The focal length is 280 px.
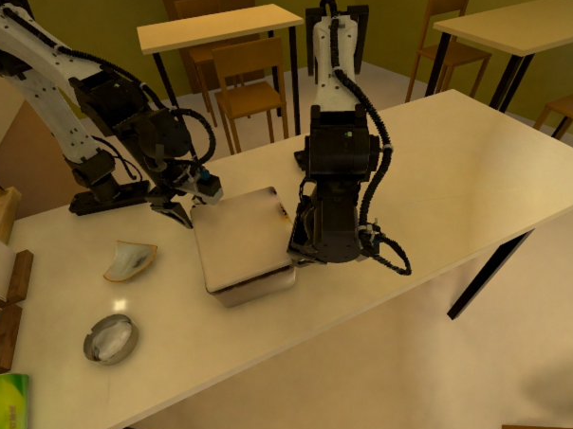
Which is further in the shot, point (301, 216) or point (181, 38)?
point (181, 38)

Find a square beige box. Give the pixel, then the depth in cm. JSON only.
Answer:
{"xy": [233, 239], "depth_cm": 54.0}

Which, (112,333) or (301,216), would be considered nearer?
(301,216)

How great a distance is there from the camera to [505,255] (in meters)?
1.03

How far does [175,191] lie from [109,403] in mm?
361

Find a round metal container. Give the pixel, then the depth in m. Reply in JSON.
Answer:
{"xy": [122, 335], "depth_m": 0.539}

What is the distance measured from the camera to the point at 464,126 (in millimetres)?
924

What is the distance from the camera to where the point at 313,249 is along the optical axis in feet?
1.11

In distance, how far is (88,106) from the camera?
1.393ft

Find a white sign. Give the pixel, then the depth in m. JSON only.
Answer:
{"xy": [7, 272], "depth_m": 0.625}

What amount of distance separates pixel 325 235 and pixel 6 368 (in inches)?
24.30

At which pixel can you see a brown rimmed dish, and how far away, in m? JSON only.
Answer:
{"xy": [138, 259], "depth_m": 0.655}

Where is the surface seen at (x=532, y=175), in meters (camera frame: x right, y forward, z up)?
(0.662, 0.744, 0.104)

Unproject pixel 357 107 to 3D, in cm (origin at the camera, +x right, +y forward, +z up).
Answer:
(8.3, 32.6, 12.4)

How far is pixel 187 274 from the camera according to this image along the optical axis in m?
0.62

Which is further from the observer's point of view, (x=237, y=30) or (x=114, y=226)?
(x=237, y=30)

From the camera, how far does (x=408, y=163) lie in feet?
2.69

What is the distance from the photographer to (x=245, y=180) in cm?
82.4

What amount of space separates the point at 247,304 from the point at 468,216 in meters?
0.55

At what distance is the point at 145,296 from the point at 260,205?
0.30 metres

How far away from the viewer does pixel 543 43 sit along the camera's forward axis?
1361mm
